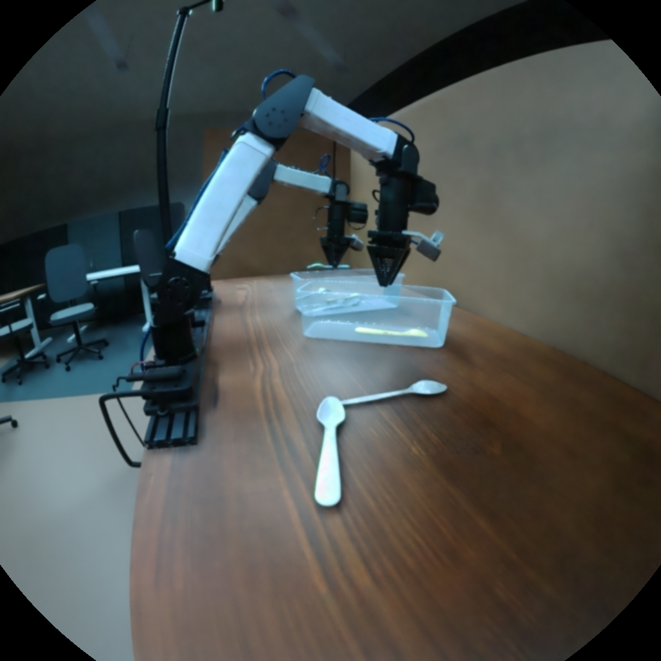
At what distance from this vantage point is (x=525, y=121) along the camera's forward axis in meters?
0.434

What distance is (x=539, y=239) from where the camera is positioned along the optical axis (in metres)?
0.515

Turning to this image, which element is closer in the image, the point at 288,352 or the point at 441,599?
the point at 441,599

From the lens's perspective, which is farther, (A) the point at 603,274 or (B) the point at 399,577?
(A) the point at 603,274

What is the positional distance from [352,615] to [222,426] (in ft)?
0.815

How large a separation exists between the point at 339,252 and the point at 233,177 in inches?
23.84

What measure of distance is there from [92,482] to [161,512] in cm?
127.4

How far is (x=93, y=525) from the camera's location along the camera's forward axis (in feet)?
2.051

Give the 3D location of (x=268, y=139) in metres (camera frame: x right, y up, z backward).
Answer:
(-0.083, 0.257, -0.308)

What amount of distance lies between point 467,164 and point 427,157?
0.195m

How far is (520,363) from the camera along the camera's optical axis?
0.453 m

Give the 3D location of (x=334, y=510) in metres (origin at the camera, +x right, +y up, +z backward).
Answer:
(0.003, -0.153, -0.202)

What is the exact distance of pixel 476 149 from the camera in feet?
2.013

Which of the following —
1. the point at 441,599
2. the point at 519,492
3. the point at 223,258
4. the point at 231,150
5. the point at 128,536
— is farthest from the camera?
the point at 223,258

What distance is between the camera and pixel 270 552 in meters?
0.160

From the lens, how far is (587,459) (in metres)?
0.205

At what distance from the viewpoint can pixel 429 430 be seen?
11.86 inches
